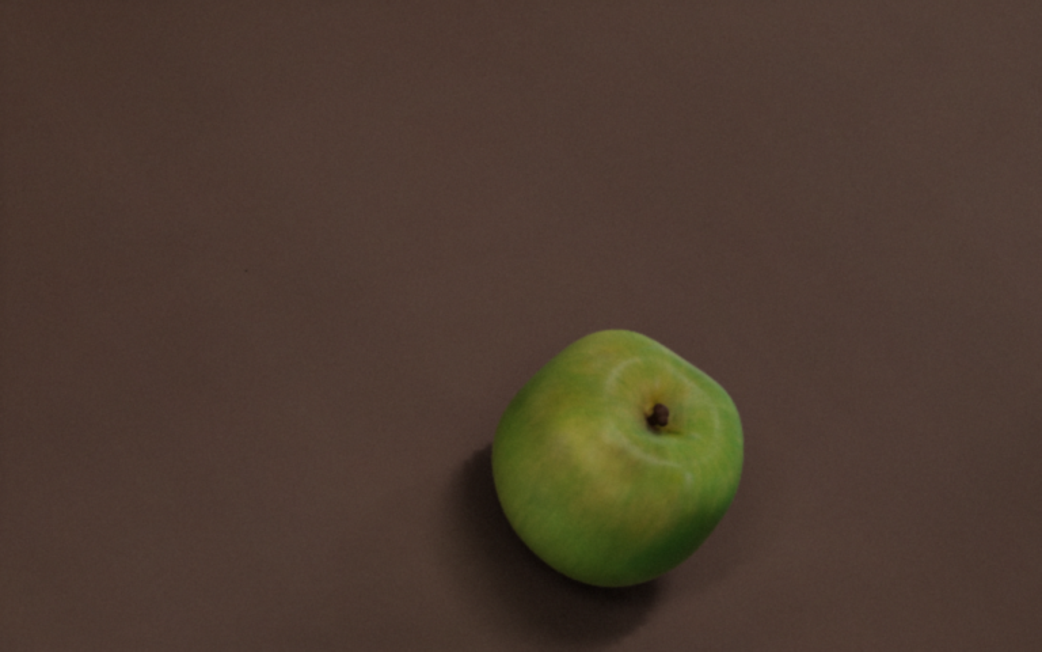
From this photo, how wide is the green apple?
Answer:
8.3cm
